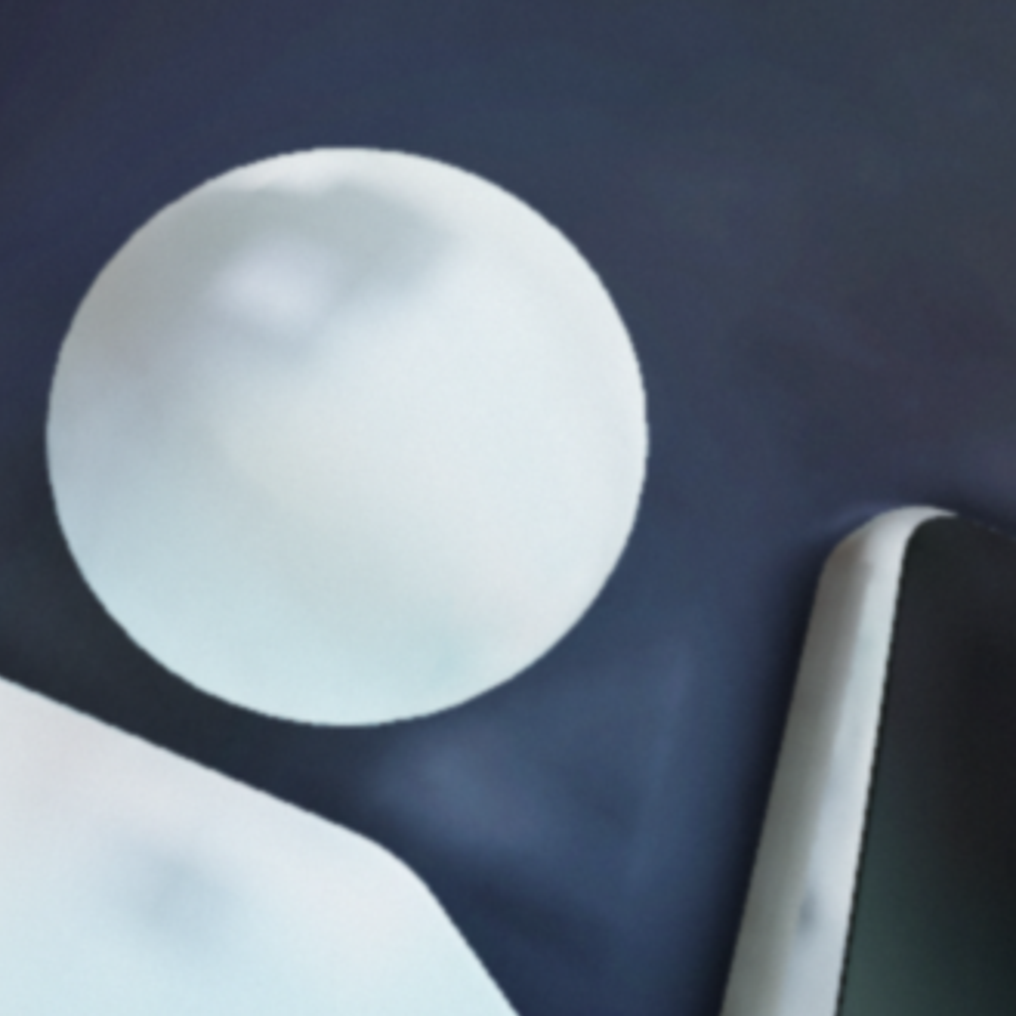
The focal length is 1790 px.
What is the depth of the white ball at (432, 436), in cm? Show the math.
Real span: about 5.6 cm
Edge pixels: (47, 436), (645, 436)
Apparent span = 645 - 47 = 598 px
Distance = focal length * real span / apparent span = 1790 * 5.6 / 598 = 16.8 cm
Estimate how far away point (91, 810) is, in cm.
16.5
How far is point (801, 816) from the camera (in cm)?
21.2
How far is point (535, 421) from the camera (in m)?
0.161
